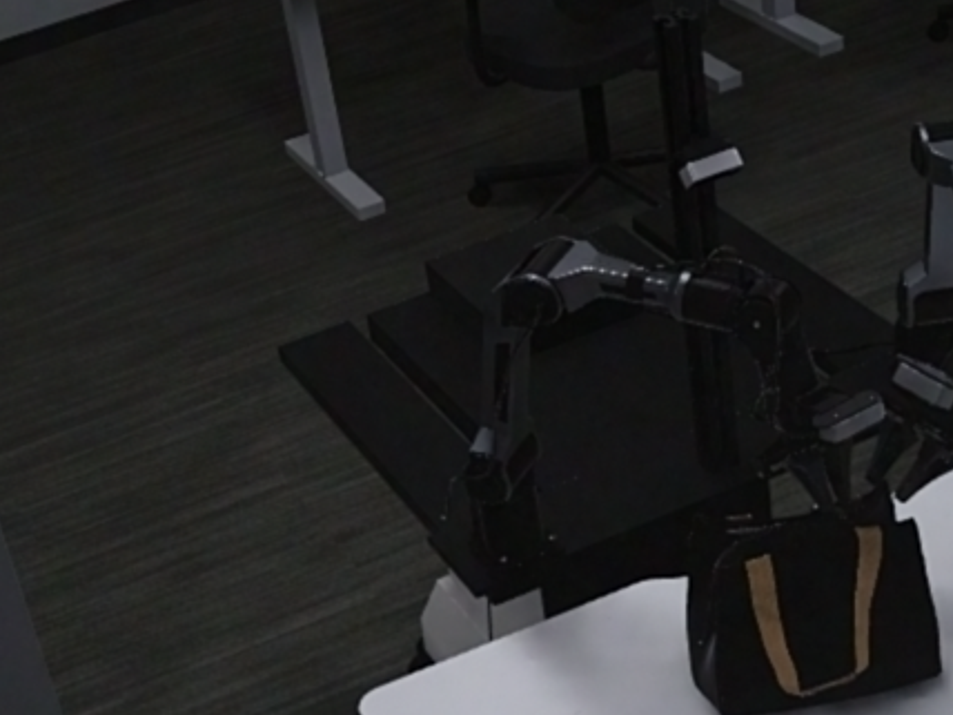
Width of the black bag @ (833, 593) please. 0.27 metres.
